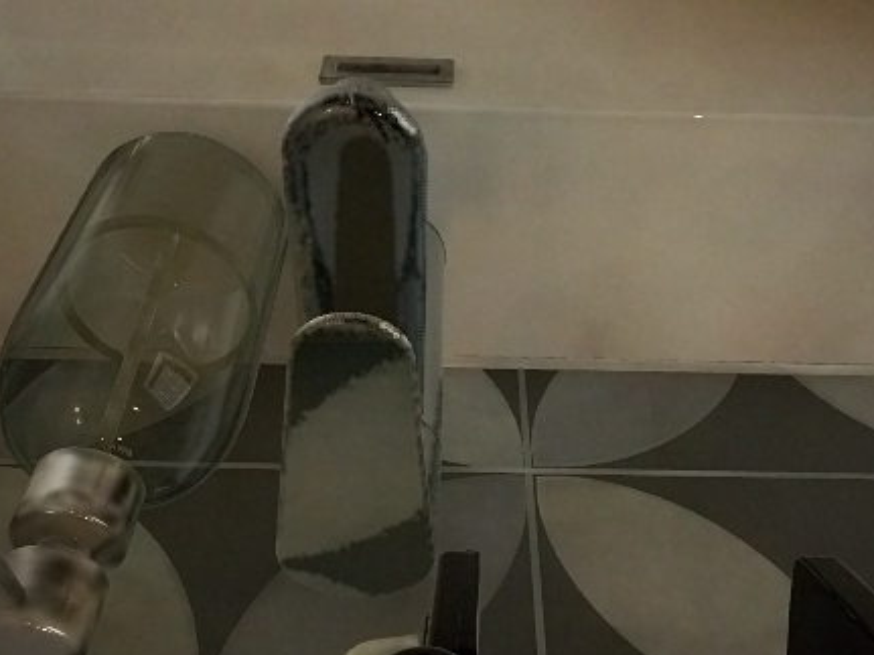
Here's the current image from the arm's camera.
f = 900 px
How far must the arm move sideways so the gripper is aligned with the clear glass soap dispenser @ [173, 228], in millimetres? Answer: Left by 122 millimetres.
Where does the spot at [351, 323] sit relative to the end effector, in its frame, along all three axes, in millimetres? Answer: Left by 54 millimetres; up by 43 millimetres; forward by 38 millimetres.
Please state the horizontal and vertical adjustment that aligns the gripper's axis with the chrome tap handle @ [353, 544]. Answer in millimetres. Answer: Left by 62 millimetres; down by 29 millimetres.
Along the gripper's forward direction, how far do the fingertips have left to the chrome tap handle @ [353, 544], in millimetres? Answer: About 87 millimetres.
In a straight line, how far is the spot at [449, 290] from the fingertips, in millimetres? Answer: About 234 millimetres.
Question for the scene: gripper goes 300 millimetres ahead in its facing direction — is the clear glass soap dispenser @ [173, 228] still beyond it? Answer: No.
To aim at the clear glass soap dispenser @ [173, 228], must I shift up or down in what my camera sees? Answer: Up.
